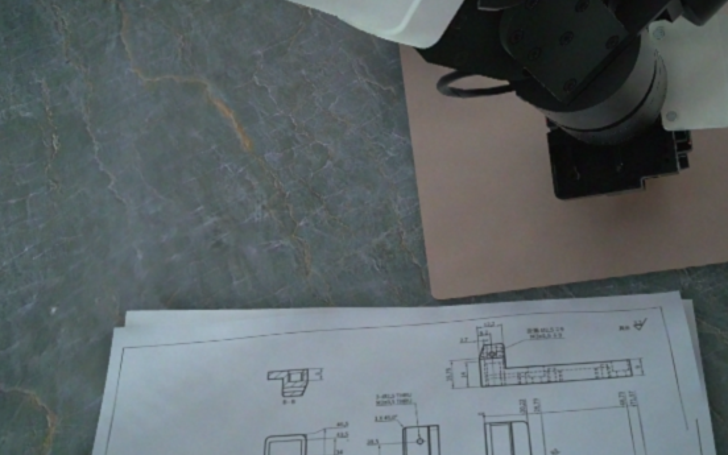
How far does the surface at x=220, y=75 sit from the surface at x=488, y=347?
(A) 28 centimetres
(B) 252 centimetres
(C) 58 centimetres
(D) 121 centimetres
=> A
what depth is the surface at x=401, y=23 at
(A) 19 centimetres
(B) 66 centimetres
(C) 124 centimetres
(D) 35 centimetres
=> D
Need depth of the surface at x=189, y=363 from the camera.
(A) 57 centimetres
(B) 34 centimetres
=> A
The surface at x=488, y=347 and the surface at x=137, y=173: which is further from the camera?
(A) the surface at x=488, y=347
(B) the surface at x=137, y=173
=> B
